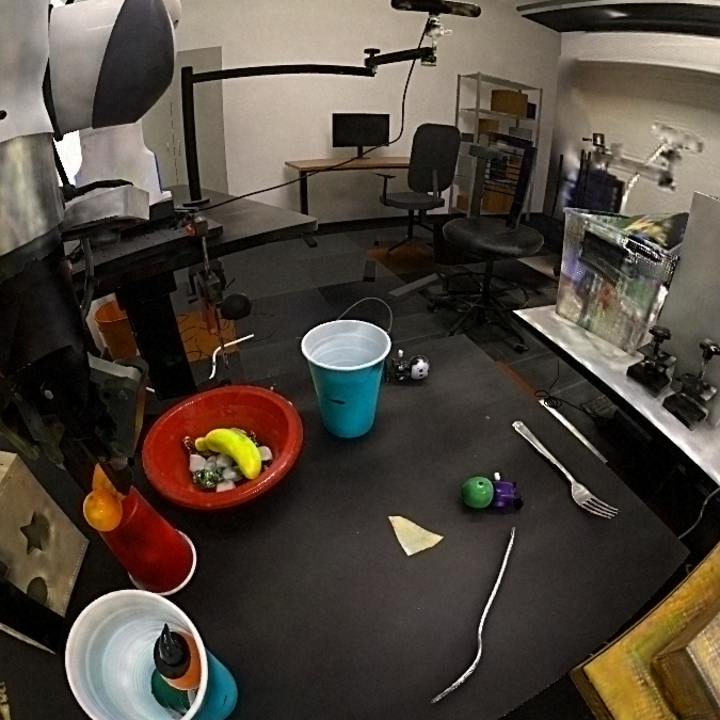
The nearer to the camera, of point [495, 396] and the blue cup at pixel [110, 666], is the blue cup at pixel [110, 666].
Of the orange toy at pixel [107, 518] and the wooden toy box at pixel [40, 532], the lower depth value goes to the orange toy.
In the comparison between the small silver box at pixel [710, 617] and the red bowl at pixel [285, 422], the closer to the camera is the small silver box.
Point [258, 218] has a depth from the camera of 618 millimeters.
